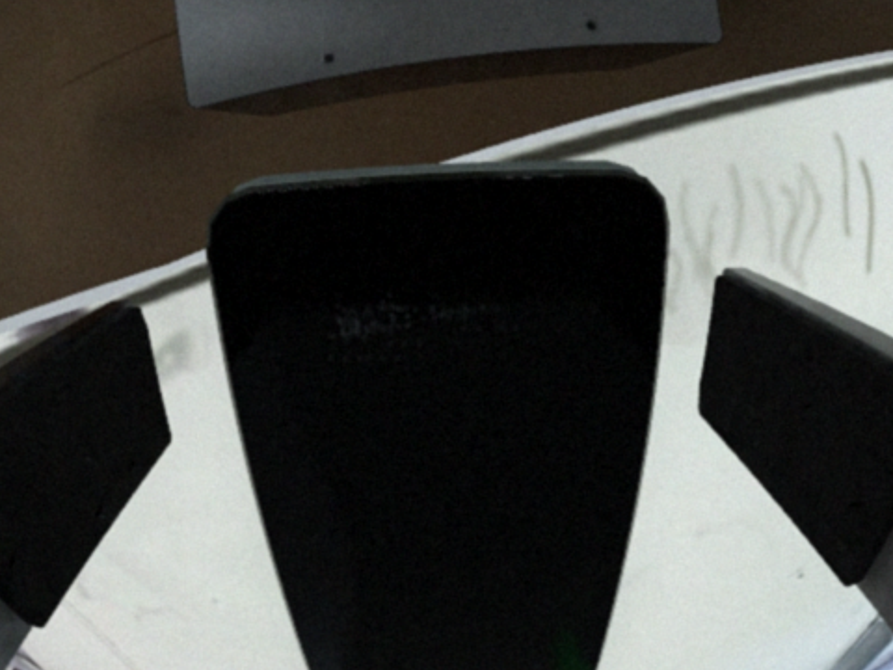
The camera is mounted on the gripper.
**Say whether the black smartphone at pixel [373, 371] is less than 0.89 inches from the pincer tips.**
yep

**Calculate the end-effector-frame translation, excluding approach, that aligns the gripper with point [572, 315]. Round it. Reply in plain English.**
Before approaching point [572, 315], the arm must first move 1 inch to the right and 0 inches up.

